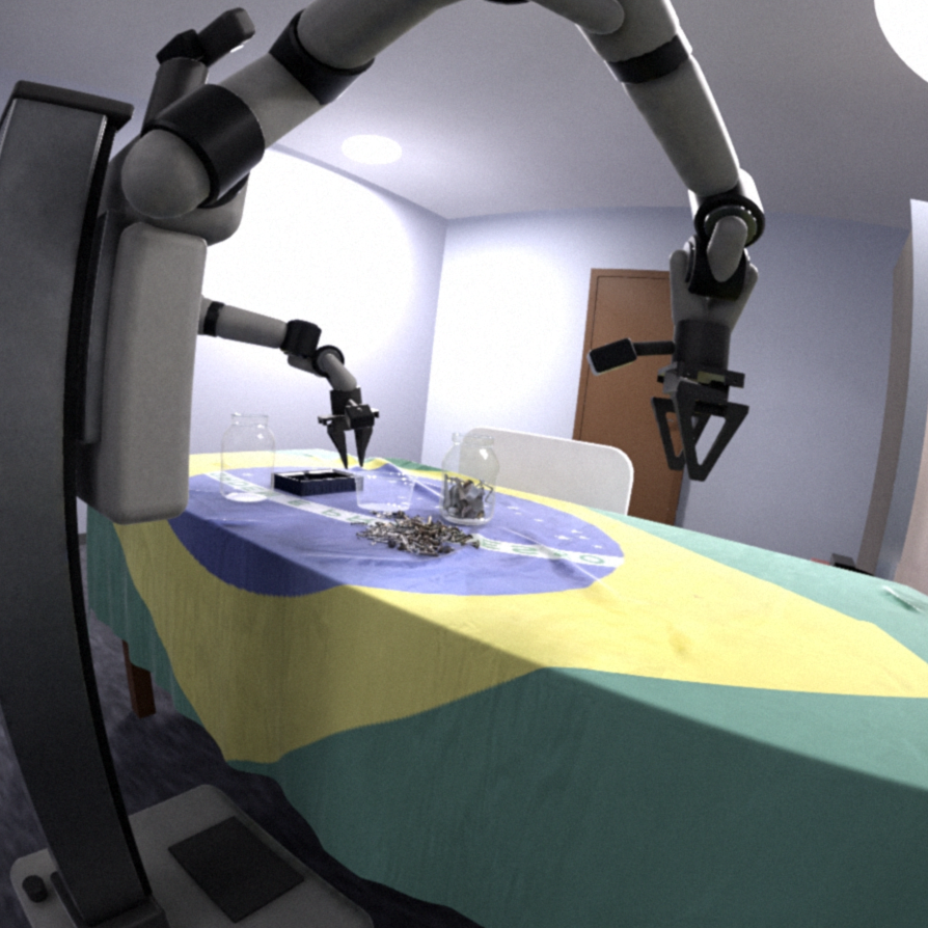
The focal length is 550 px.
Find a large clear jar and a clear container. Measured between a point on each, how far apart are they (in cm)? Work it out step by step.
Large clear jar: at (457, 499), depth ≈ 95.6 cm
Clear container: at (371, 490), depth ≈ 97.3 cm
Gap across the image ≈ 15.5 cm
Depth gap = 97.3 − 95.6 = 1.7 cm
Distance = √(gap across the image² + depth gap²) = √(15.5² + 1.7²) = 15.6 cm
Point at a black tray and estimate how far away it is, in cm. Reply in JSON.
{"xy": [322, 476], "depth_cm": 121.1}
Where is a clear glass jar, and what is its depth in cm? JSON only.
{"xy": [240, 452], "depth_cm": 92.7}
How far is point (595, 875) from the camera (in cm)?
45.3
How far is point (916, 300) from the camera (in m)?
1.10
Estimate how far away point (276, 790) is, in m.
1.20
